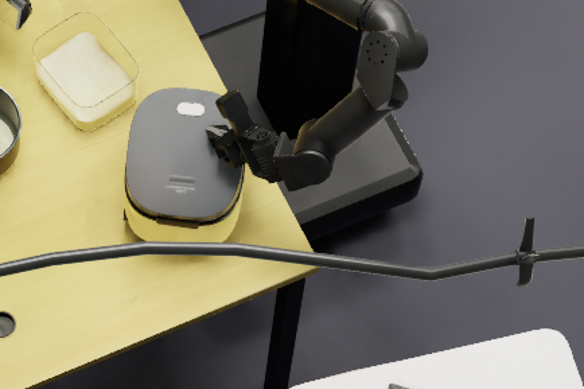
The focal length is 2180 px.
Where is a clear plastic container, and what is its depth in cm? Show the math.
Pixel: (77, 115)
Opposite edges: (53, 26), (119, 114)
Span in pixels = √((119 − 53)² + (114 − 26)²) = 110 px
Real span ≈ 23.0 cm
Depth = focal length × real span ÷ span in pixels = 2180 × 23.0 ÷ 110 = 455.8 cm
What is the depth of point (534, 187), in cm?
537.1
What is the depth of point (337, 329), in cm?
520.4
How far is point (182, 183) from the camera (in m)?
4.301
